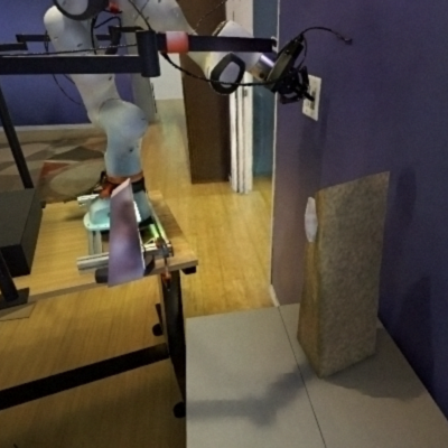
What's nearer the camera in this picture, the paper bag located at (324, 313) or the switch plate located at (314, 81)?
The paper bag sits closer.

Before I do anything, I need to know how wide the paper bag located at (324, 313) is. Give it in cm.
Best guess: 14.9 centimetres.

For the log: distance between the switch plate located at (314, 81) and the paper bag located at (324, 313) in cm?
approx 77.0 centimetres

